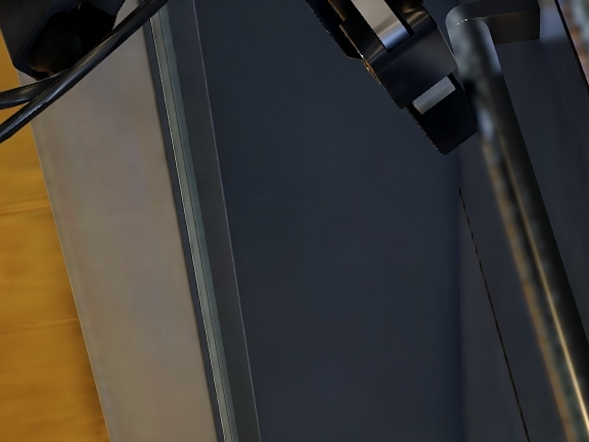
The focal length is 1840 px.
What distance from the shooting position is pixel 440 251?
1.09 metres

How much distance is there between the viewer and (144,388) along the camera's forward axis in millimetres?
1190

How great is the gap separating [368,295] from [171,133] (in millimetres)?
162

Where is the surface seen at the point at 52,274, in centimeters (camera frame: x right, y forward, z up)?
(-20.4, 155.6, -4.5)

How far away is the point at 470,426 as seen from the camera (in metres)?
1.17

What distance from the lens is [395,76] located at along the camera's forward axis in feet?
2.09

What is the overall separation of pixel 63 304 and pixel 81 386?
0.09 meters

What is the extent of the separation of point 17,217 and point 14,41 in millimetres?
1048

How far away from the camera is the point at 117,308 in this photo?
1.13m

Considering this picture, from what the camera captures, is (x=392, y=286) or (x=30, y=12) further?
(x=392, y=286)

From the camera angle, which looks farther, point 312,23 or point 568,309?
point 312,23

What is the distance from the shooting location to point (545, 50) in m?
0.72

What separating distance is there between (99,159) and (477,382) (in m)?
0.26

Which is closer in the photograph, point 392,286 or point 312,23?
point 312,23

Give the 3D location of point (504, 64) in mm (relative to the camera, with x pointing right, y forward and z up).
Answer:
(95, 828, 70)

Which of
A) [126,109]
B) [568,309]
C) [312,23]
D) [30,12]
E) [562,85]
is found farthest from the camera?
[126,109]

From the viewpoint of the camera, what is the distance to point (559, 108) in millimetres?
712

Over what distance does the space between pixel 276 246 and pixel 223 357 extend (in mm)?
150

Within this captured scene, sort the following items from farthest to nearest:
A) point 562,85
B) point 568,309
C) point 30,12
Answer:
point 562,85 → point 568,309 → point 30,12

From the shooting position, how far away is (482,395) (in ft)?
3.56

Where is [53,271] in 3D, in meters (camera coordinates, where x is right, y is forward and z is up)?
(-0.204, 1.558, -0.043)

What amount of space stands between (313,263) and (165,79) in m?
0.15

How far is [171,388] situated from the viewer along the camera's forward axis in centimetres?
119.4
